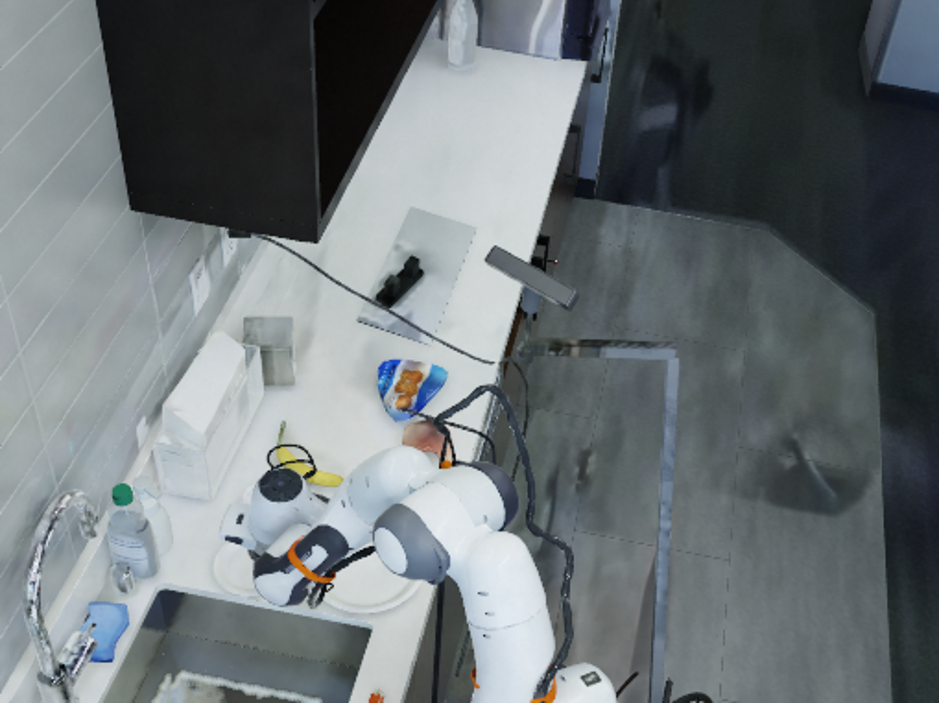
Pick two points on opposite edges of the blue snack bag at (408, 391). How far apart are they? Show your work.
Real size ≈ 13.5 cm
Edge pixels: (378, 391), (440, 391)
Size in the image = 440 - 378 = 62 px
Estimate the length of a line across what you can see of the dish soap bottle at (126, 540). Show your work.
Real size ≈ 8.2 cm
Edge pixels: (109, 544), (154, 534)
Size in the image = √((154 - 109)² + (544 - 534)²) = 46 px
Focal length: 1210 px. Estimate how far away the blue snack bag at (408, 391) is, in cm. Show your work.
Depth = focal length × real size / size in the image = 1210 × 13.5 / 62 = 263.5 cm
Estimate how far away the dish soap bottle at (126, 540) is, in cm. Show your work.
Depth = focal length × real size / size in the image = 1210 × 8.2 / 46 = 215.7 cm
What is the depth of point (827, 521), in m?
3.68
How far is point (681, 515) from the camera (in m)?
3.63
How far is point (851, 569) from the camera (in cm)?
355.5
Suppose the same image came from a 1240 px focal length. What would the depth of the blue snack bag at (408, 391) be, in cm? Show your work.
Depth = focal length × real size / size in the image = 1240 × 13.5 / 62 = 270.0 cm
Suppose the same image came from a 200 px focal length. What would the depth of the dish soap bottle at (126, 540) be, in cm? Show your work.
Depth = focal length × real size / size in the image = 200 × 8.2 / 46 = 35.7 cm
